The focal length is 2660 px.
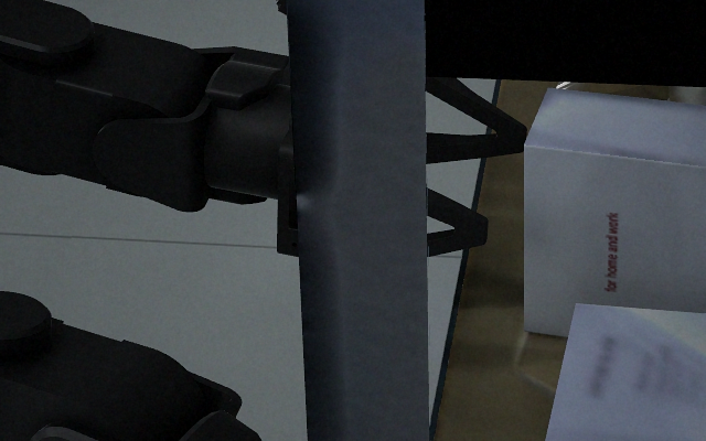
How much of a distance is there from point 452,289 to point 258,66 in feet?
3.324

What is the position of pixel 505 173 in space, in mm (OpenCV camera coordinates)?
(82, -25, 1429)

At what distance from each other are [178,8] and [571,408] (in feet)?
5.313

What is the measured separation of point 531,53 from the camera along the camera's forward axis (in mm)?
773

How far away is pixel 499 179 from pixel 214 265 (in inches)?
37.57

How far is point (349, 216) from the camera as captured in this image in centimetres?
81.3

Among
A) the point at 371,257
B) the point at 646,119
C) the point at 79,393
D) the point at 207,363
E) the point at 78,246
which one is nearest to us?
the point at 371,257

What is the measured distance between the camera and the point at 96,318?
229.6 cm

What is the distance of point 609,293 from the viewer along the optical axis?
1.281 metres

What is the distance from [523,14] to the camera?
76.6 centimetres

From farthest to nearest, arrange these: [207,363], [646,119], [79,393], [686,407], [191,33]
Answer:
[191,33] > [207,363] > [646,119] > [686,407] > [79,393]

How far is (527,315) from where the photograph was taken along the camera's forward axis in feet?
4.273

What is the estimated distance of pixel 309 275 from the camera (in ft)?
2.714

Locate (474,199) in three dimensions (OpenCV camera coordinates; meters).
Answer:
(0.065, -0.011, 1.409)

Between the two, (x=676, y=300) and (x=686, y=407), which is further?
(x=676, y=300)

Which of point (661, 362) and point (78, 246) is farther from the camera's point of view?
point (78, 246)

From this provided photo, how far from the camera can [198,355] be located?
2.246 meters

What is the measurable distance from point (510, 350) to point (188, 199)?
0.175 metres

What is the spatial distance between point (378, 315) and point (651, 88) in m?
0.691

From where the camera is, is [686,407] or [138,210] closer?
[686,407]

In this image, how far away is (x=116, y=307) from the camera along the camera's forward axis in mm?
2308

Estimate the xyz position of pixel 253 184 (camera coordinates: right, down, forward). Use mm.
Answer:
(-49, -18, 1307)

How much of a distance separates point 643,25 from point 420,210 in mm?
93
